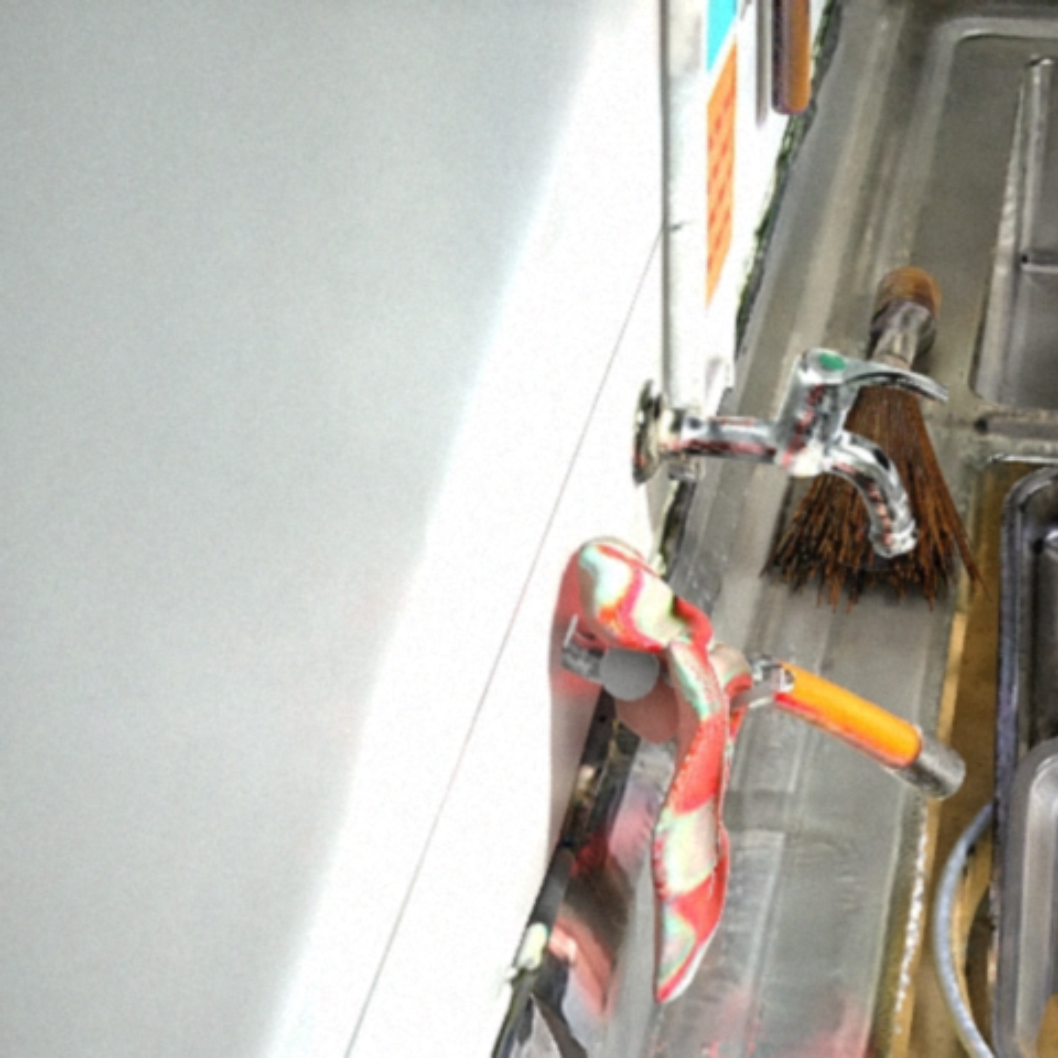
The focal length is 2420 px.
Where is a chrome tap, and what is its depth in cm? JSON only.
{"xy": [825, 441], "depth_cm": 102.8}
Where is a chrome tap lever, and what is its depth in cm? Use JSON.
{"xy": [838, 384], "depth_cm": 101.2}
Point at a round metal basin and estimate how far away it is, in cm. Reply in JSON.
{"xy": [973, 856], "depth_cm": 125.9}
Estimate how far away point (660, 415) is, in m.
1.036
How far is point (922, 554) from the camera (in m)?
1.262
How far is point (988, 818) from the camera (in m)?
1.275
